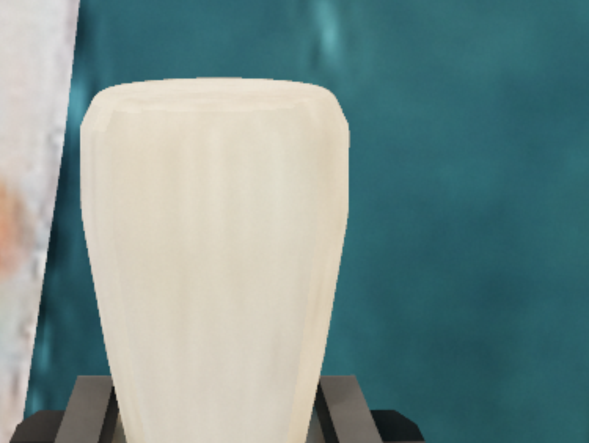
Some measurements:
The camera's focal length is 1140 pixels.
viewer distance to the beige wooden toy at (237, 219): 118mm.
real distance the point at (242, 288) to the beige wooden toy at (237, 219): 8mm.
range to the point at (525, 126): 230mm.
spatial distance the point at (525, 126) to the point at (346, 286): 48mm.
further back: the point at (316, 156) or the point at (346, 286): The point at (346, 286).
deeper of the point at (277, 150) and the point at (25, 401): The point at (25, 401).
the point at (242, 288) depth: 121mm.
